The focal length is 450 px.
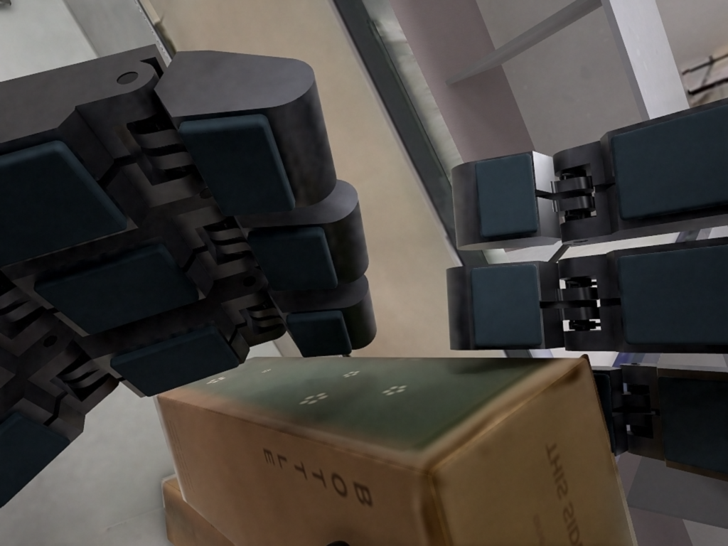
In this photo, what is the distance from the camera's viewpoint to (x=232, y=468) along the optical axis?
0.17 metres

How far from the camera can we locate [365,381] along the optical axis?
0.15 meters

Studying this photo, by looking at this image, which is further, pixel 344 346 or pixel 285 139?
pixel 344 346

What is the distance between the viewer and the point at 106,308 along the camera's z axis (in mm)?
113

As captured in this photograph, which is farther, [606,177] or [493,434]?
[606,177]

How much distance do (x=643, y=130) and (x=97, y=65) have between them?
0.401ft

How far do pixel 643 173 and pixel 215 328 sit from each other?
120 millimetres

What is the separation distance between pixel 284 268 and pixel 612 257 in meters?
0.09

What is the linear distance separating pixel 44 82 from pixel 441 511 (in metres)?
0.11

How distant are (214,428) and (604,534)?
0.13m

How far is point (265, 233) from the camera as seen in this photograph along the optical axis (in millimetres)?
104

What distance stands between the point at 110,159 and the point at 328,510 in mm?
96

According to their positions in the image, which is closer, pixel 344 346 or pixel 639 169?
pixel 639 169

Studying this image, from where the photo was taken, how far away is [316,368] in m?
0.20

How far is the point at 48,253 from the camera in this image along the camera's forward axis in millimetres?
96

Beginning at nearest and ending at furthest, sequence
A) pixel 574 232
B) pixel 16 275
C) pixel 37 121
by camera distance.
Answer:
pixel 37 121 < pixel 16 275 < pixel 574 232

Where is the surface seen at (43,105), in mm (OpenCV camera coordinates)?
(-57, -30, 81)

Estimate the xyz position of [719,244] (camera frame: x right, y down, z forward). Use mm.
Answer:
(81, -7, 104)

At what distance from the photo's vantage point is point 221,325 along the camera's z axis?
0.13 meters

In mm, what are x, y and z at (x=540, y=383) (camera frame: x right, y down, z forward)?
(43, 27, 110)

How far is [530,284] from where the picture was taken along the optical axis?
12.3cm

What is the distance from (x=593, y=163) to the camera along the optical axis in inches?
4.93

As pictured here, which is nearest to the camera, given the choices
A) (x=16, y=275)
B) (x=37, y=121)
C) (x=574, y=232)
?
(x=37, y=121)
